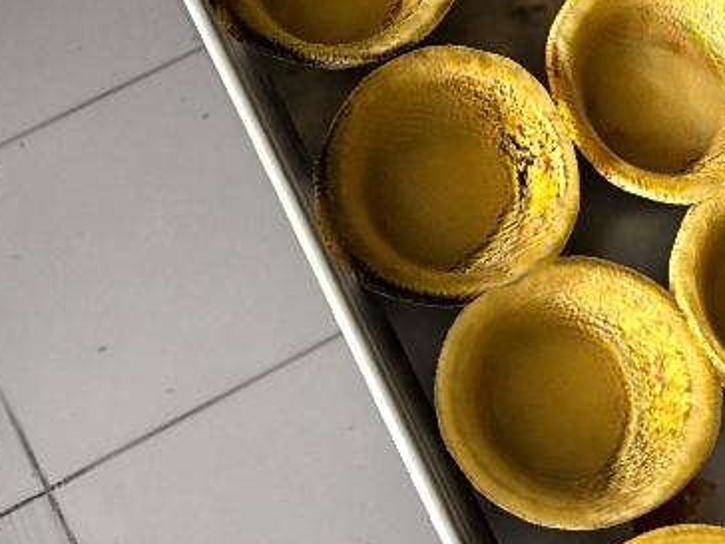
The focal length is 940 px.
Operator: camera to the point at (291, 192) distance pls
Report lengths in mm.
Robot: About 230 mm from the camera.
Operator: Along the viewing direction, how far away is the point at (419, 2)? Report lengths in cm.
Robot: Roughly 24.5 cm.
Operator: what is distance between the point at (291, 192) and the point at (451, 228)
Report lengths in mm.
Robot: Close to 43 mm.
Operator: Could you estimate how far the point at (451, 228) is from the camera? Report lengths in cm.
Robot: That's 24.4 cm.
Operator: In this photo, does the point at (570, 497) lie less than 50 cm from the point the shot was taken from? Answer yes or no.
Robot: Yes
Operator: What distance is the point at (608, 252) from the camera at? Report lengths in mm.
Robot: Roughly 245 mm from the viewpoint.
